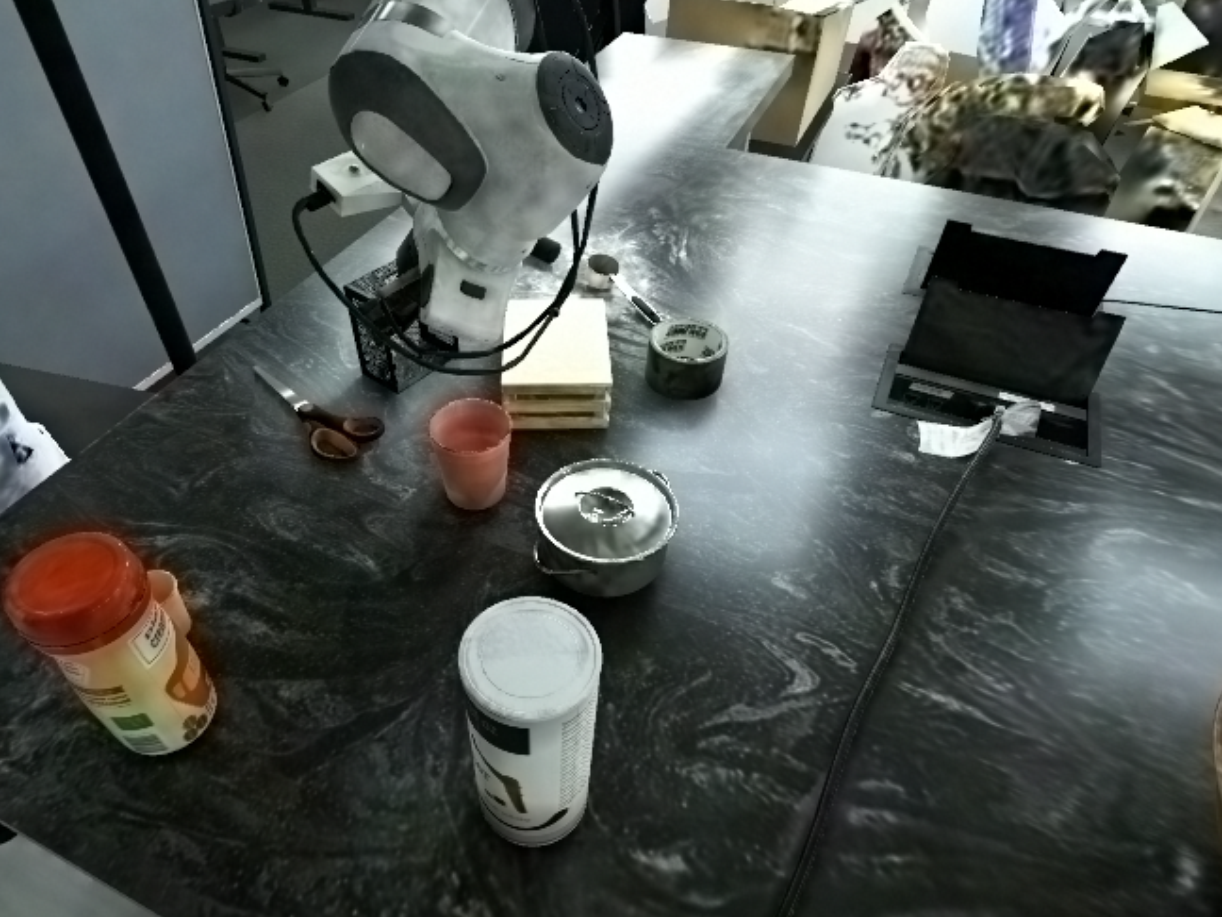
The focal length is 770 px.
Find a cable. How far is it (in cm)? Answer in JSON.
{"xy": [1021, 416], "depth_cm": 76.2}
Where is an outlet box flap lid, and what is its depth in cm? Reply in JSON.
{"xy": [998, 359], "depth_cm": 86.8}
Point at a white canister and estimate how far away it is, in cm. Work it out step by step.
Position in the image: (551, 766)
Endpoints: (475, 766), (590, 761)
Span in the image = √((590 - 475)² + (766 - 761)²) = 115 px
True span ≈ 6.9 cm
Depth = focal length × true span / span in the image = 770 × 6.9 / 115 = 46.2 cm
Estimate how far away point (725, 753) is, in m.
0.566
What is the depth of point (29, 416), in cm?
107.9
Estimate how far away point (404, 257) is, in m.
0.636
